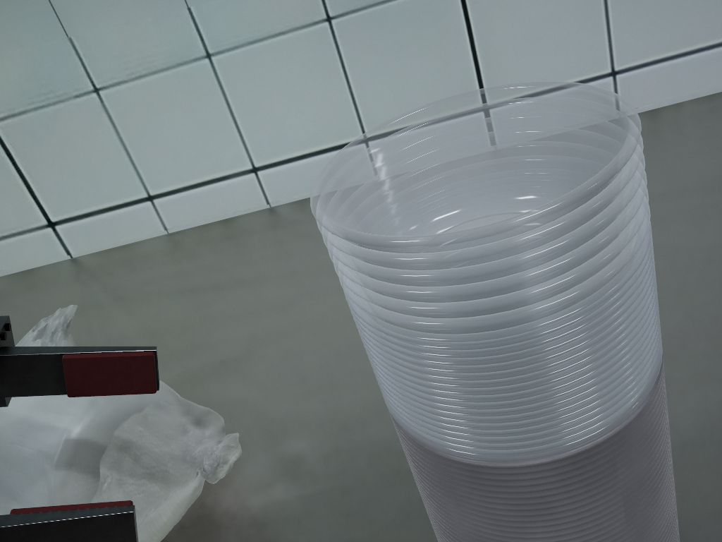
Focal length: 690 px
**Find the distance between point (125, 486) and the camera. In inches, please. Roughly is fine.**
17in

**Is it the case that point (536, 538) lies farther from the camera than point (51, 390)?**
No

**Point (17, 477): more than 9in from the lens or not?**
Yes

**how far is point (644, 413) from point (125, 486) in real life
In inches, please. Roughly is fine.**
13in

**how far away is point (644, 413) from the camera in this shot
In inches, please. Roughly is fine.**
9in

